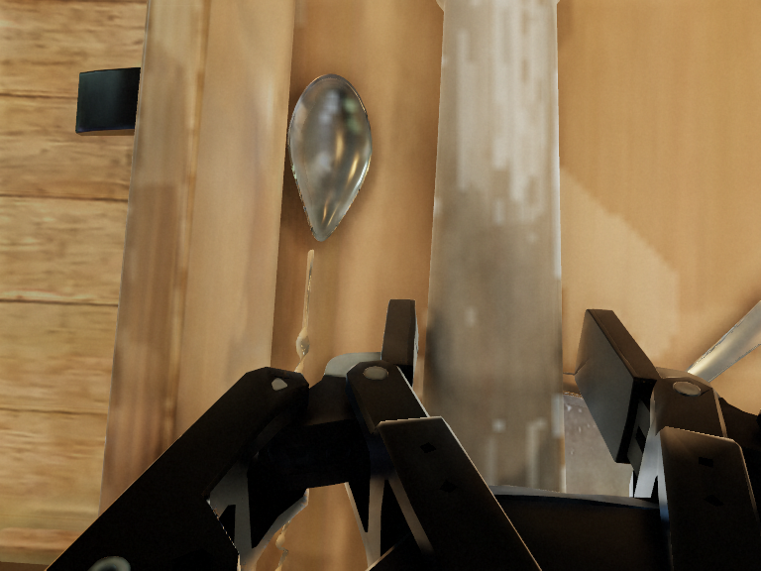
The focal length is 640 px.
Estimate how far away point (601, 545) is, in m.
0.090
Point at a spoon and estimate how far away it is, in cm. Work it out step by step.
Location: (321, 115)
Opposite edges: (315, 78), (346, 212)
Span in the image = √((346 − 315)² + (212 − 78)²) = 138 px
Actual span ≈ 4.1 cm
Distance from the camera = focal length × actual span / span in the image = 640 × 4.1 / 138 = 19.0 cm
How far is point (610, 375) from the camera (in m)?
0.147
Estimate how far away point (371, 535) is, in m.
0.112
